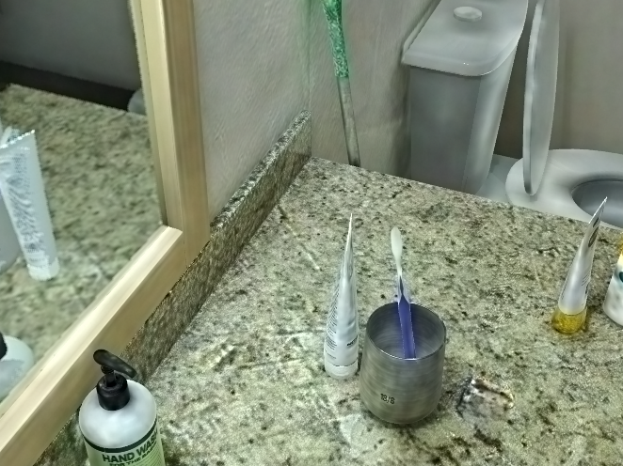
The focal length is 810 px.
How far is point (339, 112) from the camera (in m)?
1.364
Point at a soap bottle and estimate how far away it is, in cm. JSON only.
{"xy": [113, 462], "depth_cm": 71.8}
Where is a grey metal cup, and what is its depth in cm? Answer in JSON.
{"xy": [404, 391], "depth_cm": 80.0}
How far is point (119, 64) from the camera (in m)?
0.716
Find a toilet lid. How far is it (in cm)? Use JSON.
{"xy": [547, 53], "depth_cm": 172.0}
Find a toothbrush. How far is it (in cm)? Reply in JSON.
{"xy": [396, 248], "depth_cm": 81.3}
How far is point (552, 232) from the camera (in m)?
1.095
